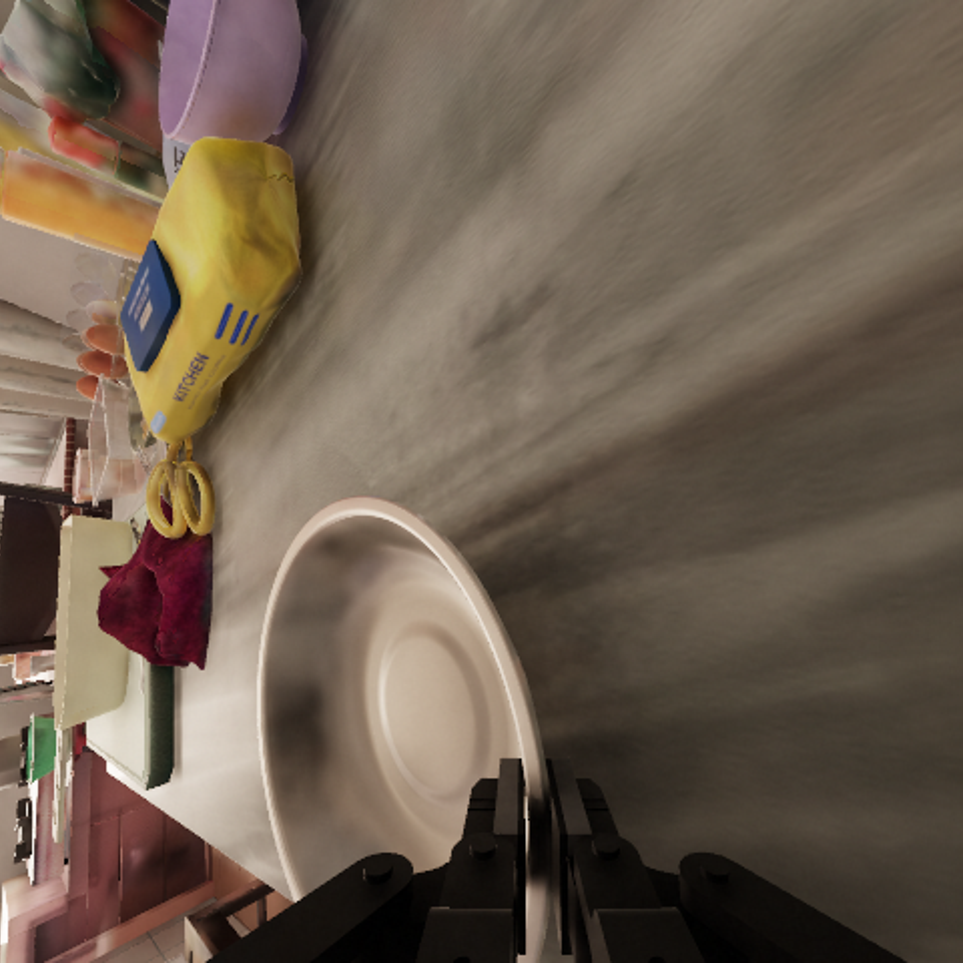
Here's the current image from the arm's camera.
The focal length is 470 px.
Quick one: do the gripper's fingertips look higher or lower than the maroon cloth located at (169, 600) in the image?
The gripper's fingertips are lower in the image.
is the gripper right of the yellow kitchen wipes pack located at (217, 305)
Yes.
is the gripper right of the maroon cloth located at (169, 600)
Yes.
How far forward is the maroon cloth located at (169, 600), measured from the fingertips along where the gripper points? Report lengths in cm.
Estimated 29.5cm.
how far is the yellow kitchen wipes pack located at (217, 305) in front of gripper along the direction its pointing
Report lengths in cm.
Roughly 17.5cm ahead of the tips.
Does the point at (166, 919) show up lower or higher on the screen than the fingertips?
The point at (166, 919) is lower in the photo.
